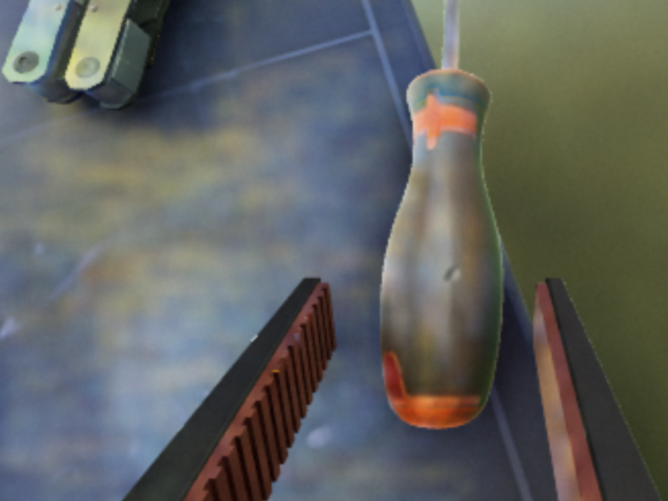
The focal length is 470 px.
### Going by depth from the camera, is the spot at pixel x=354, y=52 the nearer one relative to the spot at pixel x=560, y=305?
No

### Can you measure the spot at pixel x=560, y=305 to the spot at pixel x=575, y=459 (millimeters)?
44 mm

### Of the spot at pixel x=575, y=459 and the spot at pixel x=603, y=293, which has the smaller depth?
The spot at pixel x=575, y=459

